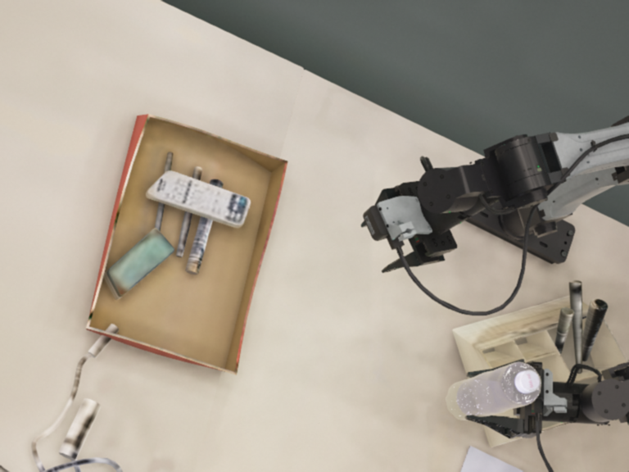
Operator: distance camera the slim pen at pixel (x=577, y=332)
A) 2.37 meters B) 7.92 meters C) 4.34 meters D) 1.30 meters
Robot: A
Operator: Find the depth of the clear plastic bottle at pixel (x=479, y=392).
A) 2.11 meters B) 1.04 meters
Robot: A
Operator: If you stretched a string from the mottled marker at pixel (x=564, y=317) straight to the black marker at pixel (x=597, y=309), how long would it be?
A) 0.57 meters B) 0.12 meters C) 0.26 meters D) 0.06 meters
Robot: D
